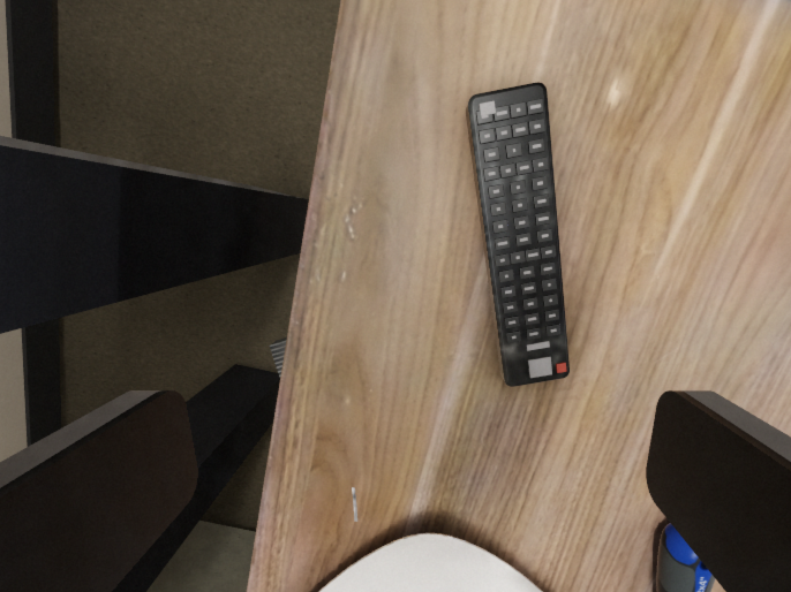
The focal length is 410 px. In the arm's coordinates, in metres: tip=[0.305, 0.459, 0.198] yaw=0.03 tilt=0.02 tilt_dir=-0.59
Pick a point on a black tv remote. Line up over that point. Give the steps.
Black tv remote: pixel (506, 186)
Spot straight below the gripper: (423, 284)
Error right in the picture ≈ 0.046 m
Error up in the picture ≈ 0.057 m
Picture right, in the arm's axes = (cos(yaw), sin(yaw)) = (cos(0.03), sin(0.03)) = (1.000, 0.030)
Picture up, in the arm's axes = (-sin(yaw), cos(yaw)) = (-0.030, 1.000)
Move = error right × picture right + error up × picture up = 0.046 × (1.000, 0.030) + 0.057 × (-0.030, 1.000) = (0.044, 0.058) m
Goal = tip + move = (0.305, 0.459) + (0.044, 0.058) = (0.349, 0.517) m
Length of the move = √(0.044² + 0.058²) = 0.073 m
Lined up before moving (within 0.02 m)? 0.073 ≥ 0.02, so no
